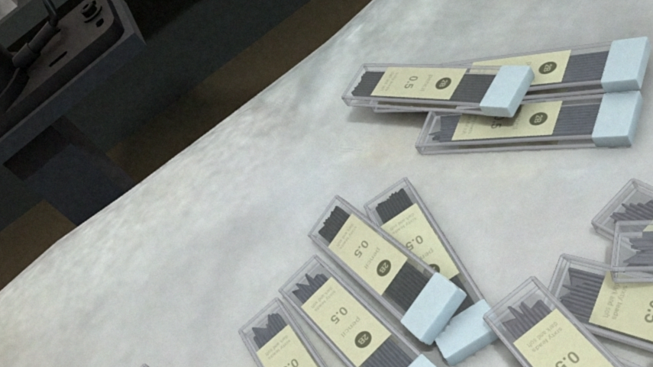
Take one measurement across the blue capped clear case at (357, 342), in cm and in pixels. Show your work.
Real size ≈ 1.8 cm
Edge pixels: (341, 359), (383, 317)
Size in the image = √((383 - 341)² + (359 - 317)²) = 59 px
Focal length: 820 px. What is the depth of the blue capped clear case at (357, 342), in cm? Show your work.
Depth = focal length · real size / size in the image = 820 · 1.8 / 59 = 25.0 cm
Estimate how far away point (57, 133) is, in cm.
53.9
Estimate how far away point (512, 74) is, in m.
0.267
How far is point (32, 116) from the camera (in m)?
0.507
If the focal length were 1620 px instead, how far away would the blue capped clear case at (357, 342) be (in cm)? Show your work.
Depth = focal length · real size / size in the image = 1620 · 1.8 / 59 = 49.4 cm
